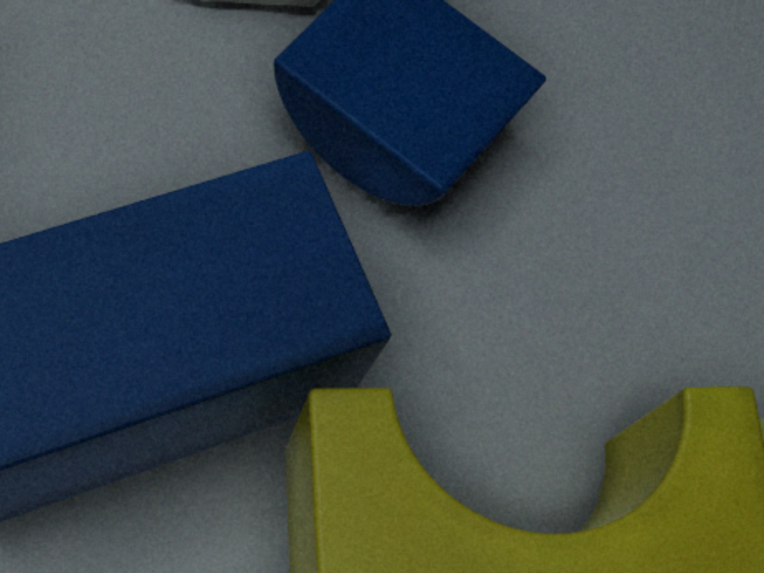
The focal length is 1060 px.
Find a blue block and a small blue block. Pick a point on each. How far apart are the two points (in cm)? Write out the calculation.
Blue block: at (28, 409), depth: about 13.3 cm
Small blue block: at (430, 78), depth: about 17.0 cm
Gap across the image: about 7.7 cm
Depth gap = 17.0 - 13.3 = 3.7 cm
Distance = sqrt(gap across the image^2 + depth gap^2) = sqrt(7.7^2 + 3.7^2) = 8.5 cm
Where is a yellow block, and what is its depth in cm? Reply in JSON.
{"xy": [718, 563], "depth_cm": 13.4}
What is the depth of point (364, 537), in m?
0.13
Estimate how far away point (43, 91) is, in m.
0.18
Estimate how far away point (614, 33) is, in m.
0.20
